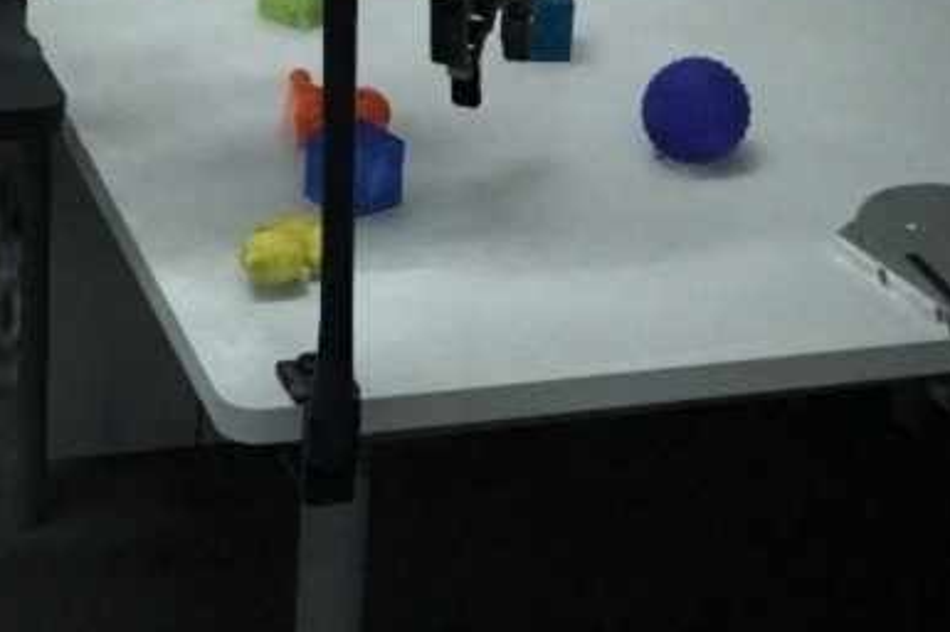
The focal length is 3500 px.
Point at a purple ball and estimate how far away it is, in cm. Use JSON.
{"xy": [684, 124], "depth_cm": 271.9}
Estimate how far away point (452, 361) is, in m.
2.441
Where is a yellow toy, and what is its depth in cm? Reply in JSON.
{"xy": [270, 248], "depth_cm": 251.1}
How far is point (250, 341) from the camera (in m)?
2.457
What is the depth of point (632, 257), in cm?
260.0
